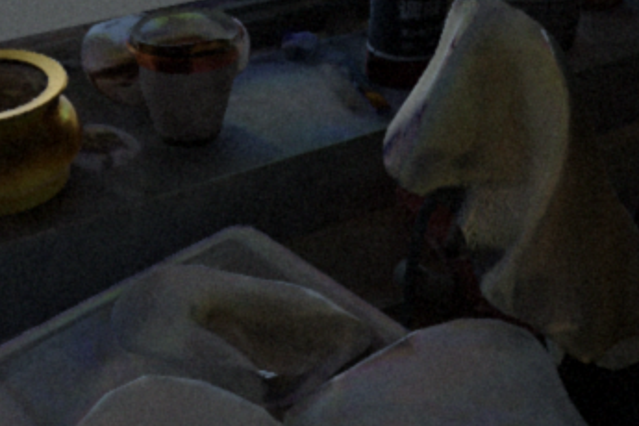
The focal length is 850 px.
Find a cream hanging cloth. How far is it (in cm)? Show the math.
Position in the image: (513, 141)
Opposite edges: (439, 40), (602, 366)
Size in pixels = √((602 − 439)² + (366 − 40)²) = 364 px
True size ≈ 18.5 cm
Depth = focal length × true size / size in pixels = 850 × 18.5 / 364 = 43.2 cm
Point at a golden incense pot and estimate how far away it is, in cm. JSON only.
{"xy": [0, 121], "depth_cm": 49.5}
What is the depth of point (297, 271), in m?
0.512
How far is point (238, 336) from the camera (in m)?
0.389
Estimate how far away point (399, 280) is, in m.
0.580
